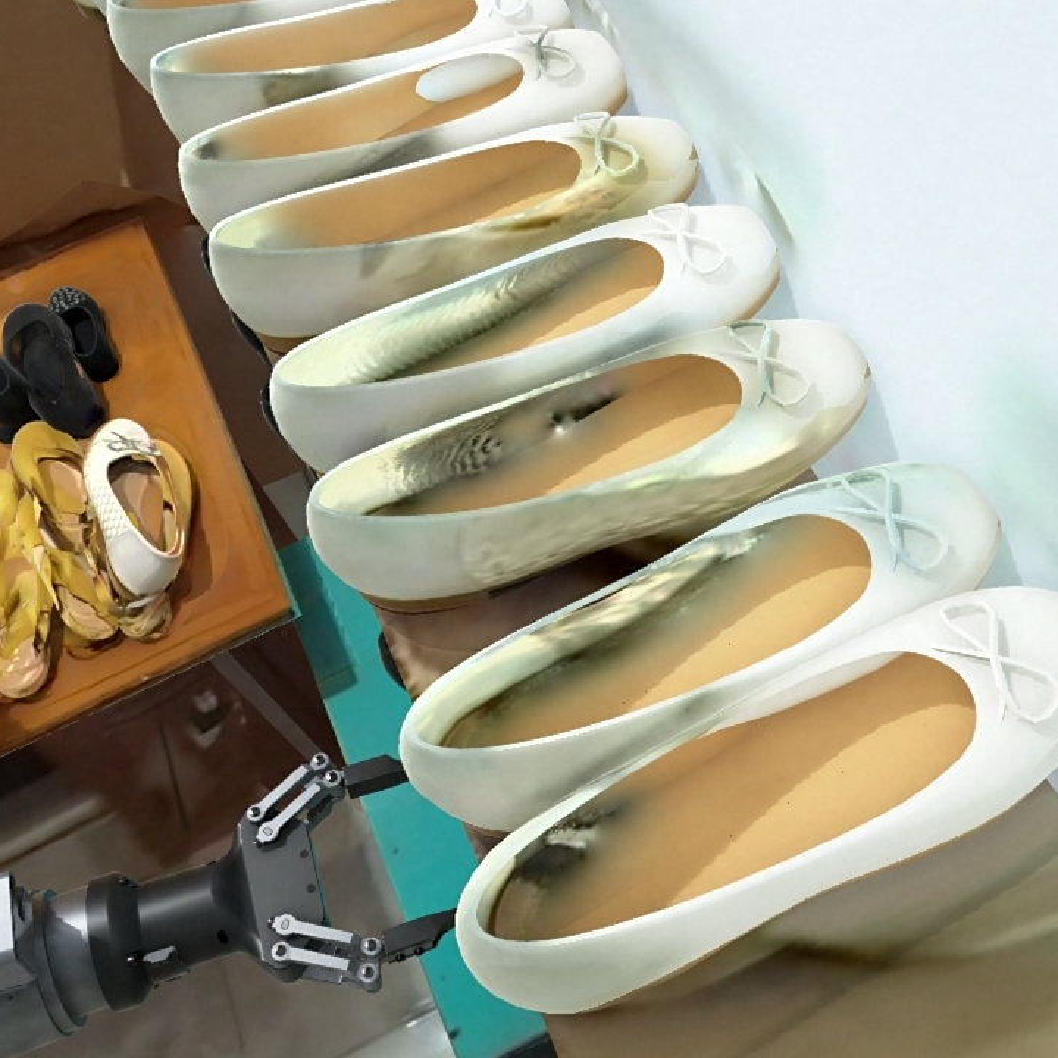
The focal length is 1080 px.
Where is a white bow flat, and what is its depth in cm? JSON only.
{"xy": [108, 465], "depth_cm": 119.3}
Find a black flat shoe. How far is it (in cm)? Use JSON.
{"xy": [68, 413], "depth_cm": 126.3}
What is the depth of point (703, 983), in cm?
37.5
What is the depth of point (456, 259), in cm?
52.8
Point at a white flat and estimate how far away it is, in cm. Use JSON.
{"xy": [666, 634], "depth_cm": 43.5}
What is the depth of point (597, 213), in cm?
53.7
